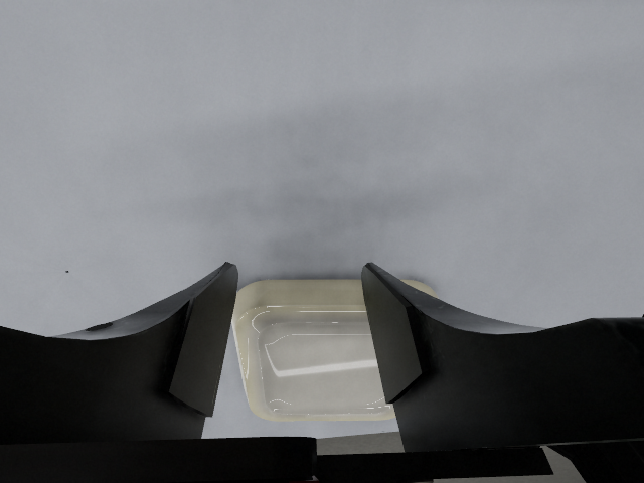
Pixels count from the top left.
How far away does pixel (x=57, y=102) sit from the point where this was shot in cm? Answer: 12.4
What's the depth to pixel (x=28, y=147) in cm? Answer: 13.3
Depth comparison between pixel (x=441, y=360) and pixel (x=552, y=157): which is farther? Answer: pixel (x=552, y=157)
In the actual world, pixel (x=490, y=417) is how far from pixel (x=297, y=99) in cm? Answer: 13.5
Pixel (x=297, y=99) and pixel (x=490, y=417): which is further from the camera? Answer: pixel (x=297, y=99)
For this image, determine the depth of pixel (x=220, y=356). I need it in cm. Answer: 11.8
